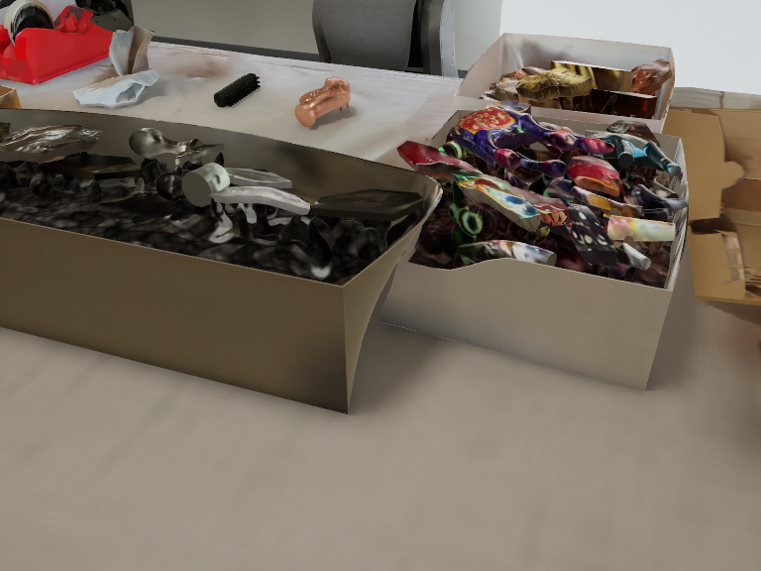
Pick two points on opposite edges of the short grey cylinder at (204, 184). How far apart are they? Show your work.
Actual span: about 4.1 cm
Opposite edges: (185, 195), (227, 173)
Span in the image = sqrt((227 - 185)^2 + (195 - 173)^2) = 47 px
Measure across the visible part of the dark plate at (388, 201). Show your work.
Actual span: about 8.8 cm
Opposite edges: (318, 200), (420, 208)
Span in the image = sqrt((420 - 318)^2 + (208 - 200)^2) = 102 px
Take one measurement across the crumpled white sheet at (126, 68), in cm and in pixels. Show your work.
Actual span: about 13.8 cm
Opposite edges: (101, 105), (152, 30)
Span in the image = sqrt((152 - 101)^2 + (105 - 30)^2) = 91 px
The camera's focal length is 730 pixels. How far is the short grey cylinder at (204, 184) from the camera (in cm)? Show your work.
Depth = focal length * actual span / span in the image = 730 * 4.1 / 47 = 63.7 cm
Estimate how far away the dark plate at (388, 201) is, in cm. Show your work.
Depth = focal length * actual span / span in the image = 730 * 8.8 / 102 = 63.0 cm
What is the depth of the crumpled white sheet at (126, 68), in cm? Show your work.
Depth = focal length * actual span / span in the image = 730 * 13.8 / 91 = 110.7 cm
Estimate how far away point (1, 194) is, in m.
0.70
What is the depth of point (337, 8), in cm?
123.7
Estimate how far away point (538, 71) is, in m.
1.01
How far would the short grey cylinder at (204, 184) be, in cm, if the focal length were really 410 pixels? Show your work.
Depth = focal length * actual span / span in the image = 410 * 4.1 / 47 = 35.8 cm
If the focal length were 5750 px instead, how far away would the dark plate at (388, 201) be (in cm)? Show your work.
Depth = focal length * actual span / span in the image = 5750 * 8.8 / 102 = 496.1 cm
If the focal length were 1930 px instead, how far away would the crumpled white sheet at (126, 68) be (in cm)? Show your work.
Depth = focal length * actual span / span in the image = 1930 * 13.8 / 91 = 292.7 cm
